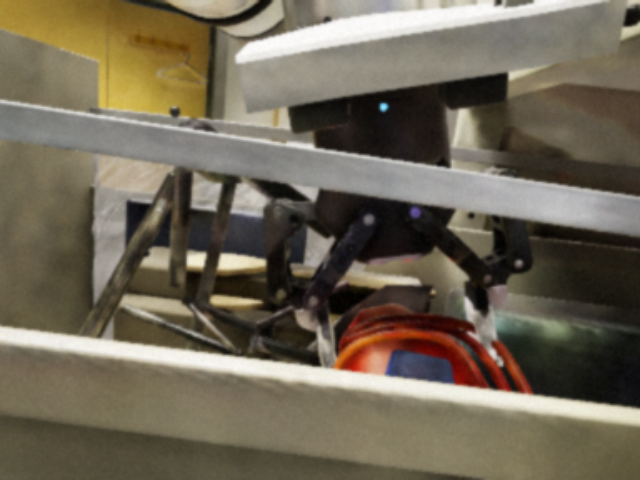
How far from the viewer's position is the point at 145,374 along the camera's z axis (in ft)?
0.461

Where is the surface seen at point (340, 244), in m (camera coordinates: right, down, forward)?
(0.012, 0.002, 0.253)

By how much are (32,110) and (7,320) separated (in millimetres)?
286

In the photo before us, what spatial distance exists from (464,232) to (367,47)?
32.6 centimetres

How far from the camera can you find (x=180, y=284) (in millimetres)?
308

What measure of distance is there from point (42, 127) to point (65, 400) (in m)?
0.088

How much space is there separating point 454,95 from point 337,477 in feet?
0.470

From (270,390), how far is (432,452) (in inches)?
2.10

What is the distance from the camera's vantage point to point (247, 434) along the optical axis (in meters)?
0.143

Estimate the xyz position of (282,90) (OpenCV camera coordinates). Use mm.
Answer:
(-13, -53, 162)

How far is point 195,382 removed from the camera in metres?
0.140

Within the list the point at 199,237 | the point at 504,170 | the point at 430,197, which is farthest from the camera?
the point at 199,237

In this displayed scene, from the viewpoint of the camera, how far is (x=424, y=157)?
0.748 ft

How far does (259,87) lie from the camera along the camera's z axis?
161mm

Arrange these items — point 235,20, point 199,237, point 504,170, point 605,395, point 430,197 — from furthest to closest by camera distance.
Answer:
point 199,237 → point 605,395 → point 235,20 → point 504,170 → point 430,197

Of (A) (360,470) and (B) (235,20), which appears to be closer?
(A) (360,470)

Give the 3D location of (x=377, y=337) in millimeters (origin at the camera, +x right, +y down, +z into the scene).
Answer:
(33, 55, 260)

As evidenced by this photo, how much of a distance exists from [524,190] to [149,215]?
0.228 m

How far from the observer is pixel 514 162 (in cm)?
43.3

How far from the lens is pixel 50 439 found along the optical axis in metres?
0.155

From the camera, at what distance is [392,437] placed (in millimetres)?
141

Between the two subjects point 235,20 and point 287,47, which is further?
point 235,20
